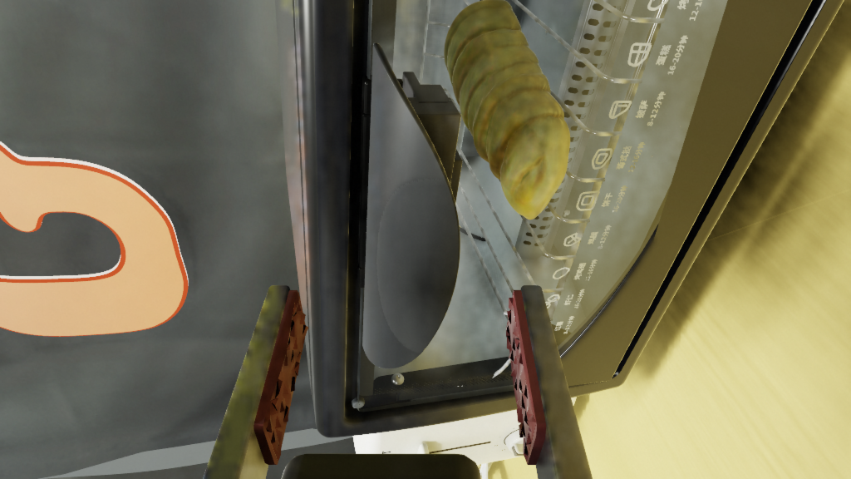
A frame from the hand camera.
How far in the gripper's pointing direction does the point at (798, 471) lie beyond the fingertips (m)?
0.012 metres

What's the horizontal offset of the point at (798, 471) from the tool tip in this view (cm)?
16.6 centimetres to the right

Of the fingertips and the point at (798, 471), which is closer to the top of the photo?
the fingertips

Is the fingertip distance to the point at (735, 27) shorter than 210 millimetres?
yes

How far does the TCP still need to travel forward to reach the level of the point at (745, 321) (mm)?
68 millimetres

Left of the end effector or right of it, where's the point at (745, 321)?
right

